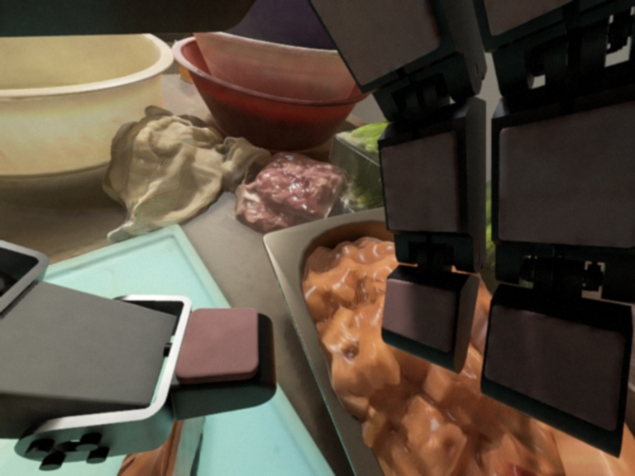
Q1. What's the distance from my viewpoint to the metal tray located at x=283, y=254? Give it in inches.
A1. 8.1 inches

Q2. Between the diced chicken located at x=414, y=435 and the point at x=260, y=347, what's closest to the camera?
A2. the point at x=260, y=347

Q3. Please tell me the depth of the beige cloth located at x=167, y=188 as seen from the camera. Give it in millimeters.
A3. 271 millimeters

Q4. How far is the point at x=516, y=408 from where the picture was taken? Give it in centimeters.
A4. 6.6 centimeters

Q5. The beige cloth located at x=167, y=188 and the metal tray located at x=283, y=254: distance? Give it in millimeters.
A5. 168 millimeters

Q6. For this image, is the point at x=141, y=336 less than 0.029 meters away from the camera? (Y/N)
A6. N

